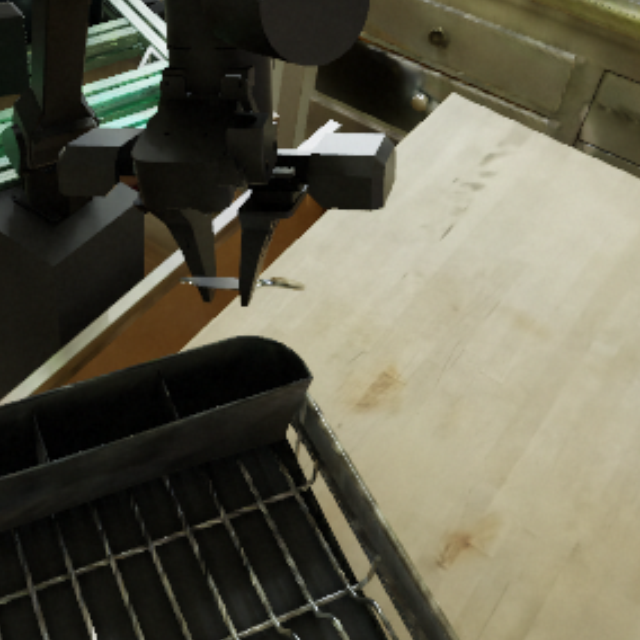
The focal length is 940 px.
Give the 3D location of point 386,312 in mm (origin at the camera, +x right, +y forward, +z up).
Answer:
(64, 969, 10)

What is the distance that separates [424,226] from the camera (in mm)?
1060

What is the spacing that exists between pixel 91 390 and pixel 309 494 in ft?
0.66

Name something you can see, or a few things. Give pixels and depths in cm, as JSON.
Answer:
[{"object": "kitchen drawer", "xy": [388, 12], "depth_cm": 164.3}, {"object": "dark grey container", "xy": [140, 442], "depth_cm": 66.7}]

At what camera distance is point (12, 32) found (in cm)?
100.3

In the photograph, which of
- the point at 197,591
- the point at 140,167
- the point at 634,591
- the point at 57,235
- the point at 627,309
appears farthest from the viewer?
the point at 627,309

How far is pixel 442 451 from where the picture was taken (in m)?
0.87

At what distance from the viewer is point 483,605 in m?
0.79

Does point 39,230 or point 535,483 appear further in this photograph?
point 39,230

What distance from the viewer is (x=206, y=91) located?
18.93 inches

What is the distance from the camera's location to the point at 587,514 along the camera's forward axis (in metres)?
0.85

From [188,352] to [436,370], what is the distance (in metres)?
0.31

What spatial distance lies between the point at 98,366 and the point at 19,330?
15.1 centimetres

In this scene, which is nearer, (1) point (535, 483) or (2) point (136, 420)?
(2) point (136, 420)

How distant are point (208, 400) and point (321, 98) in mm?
1228

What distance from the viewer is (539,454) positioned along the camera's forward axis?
2.908ft

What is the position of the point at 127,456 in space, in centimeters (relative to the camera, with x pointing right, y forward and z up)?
(-14.0, 68.0, -9.8)

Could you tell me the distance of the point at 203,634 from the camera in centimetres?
69.0
